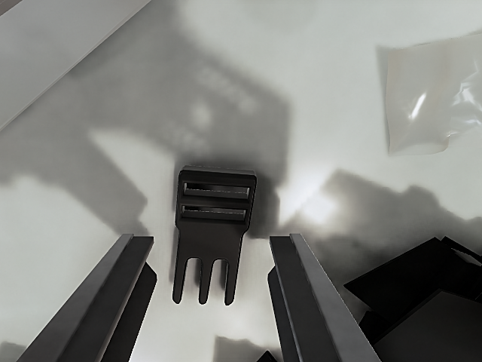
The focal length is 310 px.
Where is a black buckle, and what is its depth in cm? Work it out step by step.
Pixel: (210, 239)
Edges: (178, 234), (242, 239)
Apparent size = √((242 − 178)² + (239 − 234)²) = 64 px
Actual size ≈ 2.6 cm
Depth = focal length × actual size ÷ apparent size = 310 × 2.6 ÷ 64 = 12.6 cm
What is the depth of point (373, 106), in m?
0.12
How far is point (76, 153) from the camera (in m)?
0.12
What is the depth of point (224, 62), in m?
0.11
